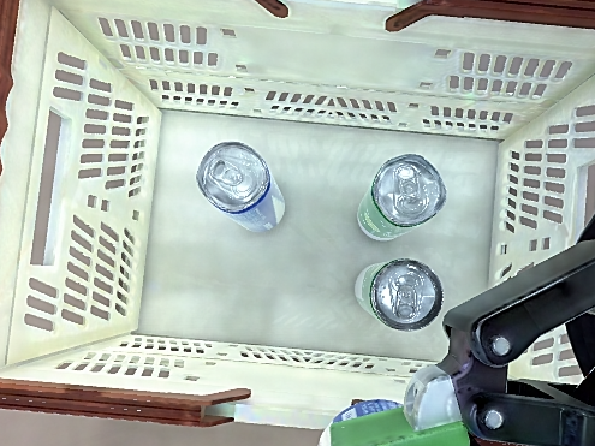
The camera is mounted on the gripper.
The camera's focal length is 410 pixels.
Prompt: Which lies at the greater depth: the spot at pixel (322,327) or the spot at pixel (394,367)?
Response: spot at pixel (322,327)

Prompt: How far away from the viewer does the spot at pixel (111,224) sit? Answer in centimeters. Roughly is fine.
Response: 36

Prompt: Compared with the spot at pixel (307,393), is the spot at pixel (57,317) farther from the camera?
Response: yep

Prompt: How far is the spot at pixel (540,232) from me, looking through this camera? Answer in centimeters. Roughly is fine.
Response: 32

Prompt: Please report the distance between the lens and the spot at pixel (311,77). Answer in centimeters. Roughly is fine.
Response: 34

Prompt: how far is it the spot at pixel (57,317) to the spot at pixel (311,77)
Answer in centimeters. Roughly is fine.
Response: 26

